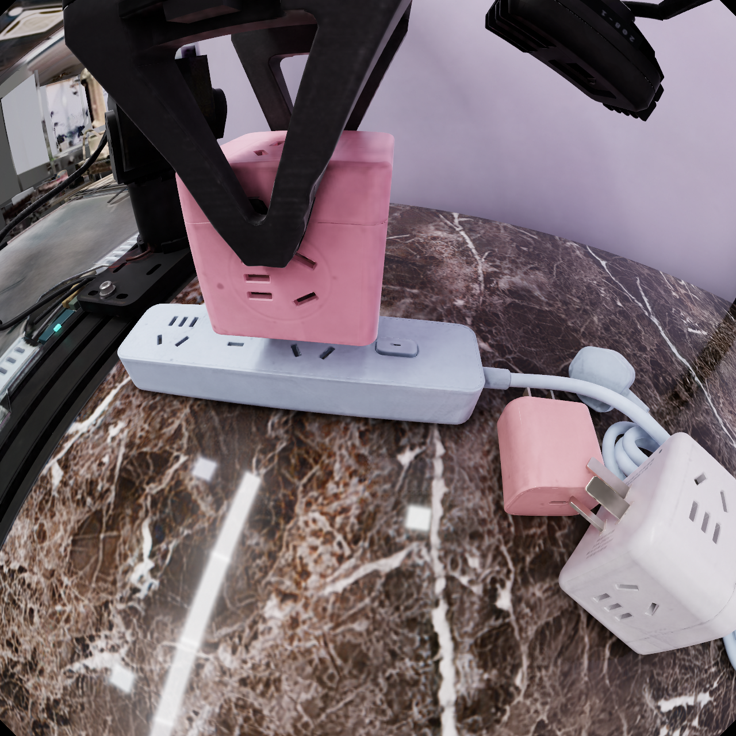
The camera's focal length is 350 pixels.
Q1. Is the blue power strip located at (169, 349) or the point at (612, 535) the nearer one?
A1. point at (612, 535)

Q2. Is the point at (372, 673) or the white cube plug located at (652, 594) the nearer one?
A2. white cube plug located at (652, 594)

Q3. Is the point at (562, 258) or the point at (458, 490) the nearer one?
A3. point at (458, 490)

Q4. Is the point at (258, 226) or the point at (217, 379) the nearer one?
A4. point at (258, 226)

